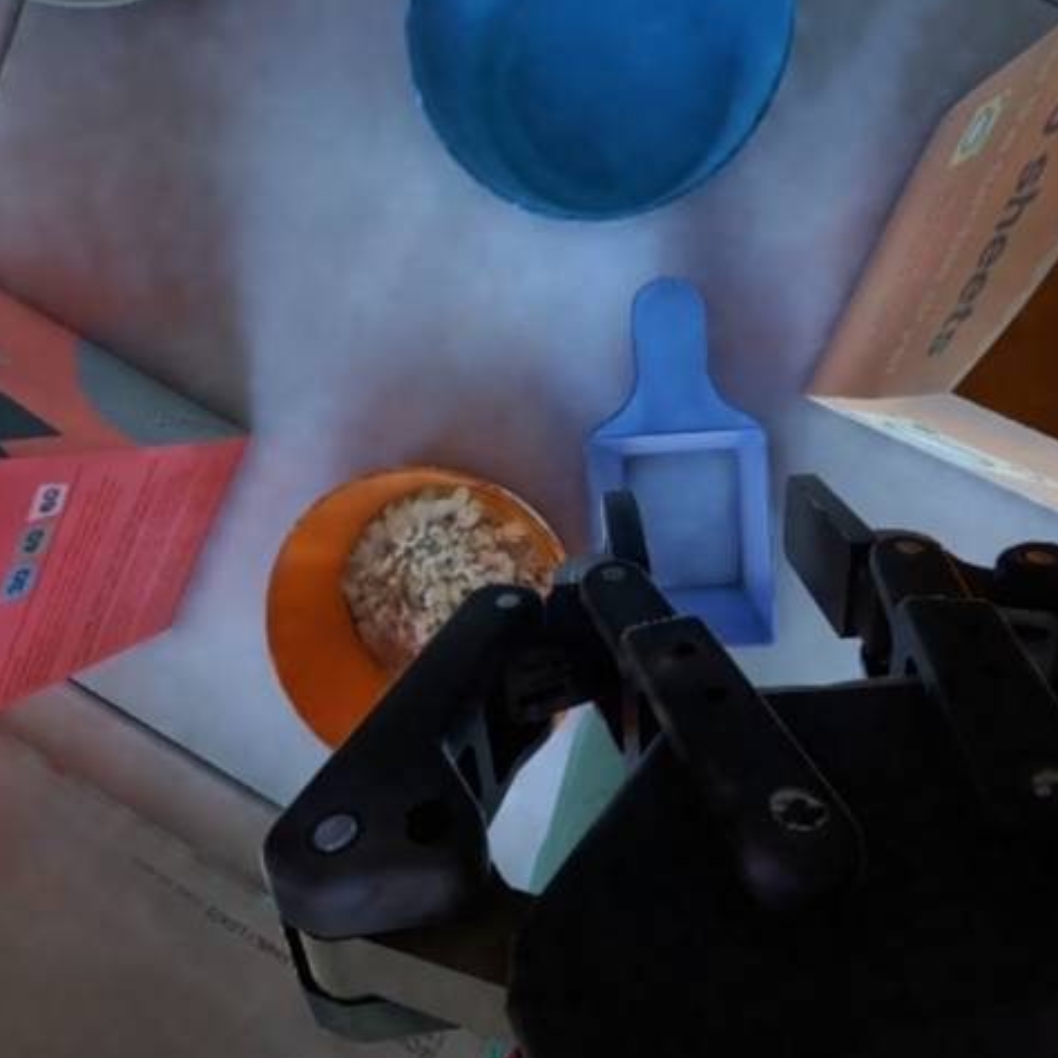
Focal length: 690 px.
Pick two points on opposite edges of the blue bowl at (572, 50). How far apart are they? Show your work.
Actual span ~ 12.1 cm
Opposite edges: (404, 11), (796, 11)
Apparent span = 796 - 404 = 392 px
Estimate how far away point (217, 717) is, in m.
0.321
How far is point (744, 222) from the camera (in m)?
0.258
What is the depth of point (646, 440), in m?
0.248
